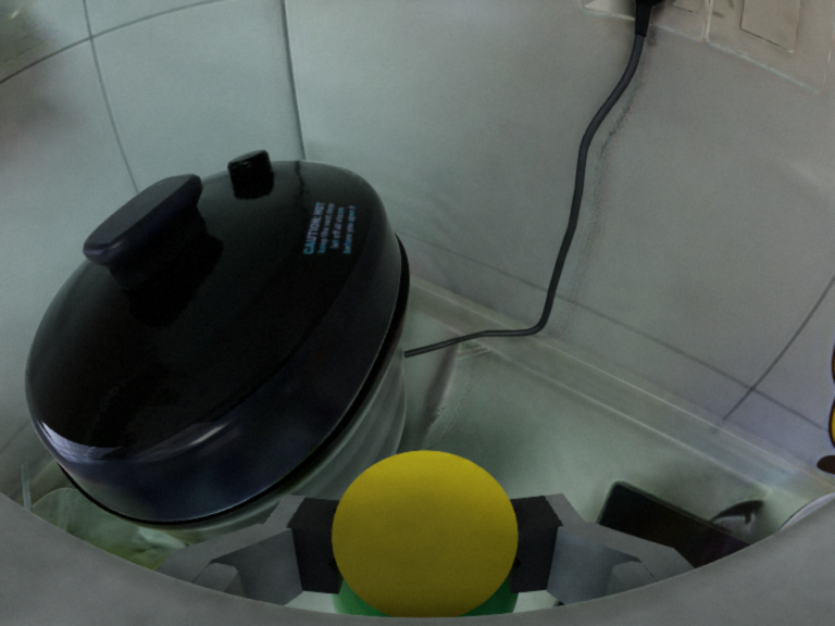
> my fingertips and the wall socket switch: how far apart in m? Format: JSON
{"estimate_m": 0.307}
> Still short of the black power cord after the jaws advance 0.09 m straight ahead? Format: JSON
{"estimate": true}
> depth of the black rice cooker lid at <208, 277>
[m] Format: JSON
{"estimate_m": 0.171}
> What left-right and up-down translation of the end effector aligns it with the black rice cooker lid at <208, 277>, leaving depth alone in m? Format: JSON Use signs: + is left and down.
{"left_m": 0.109, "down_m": -0.069}
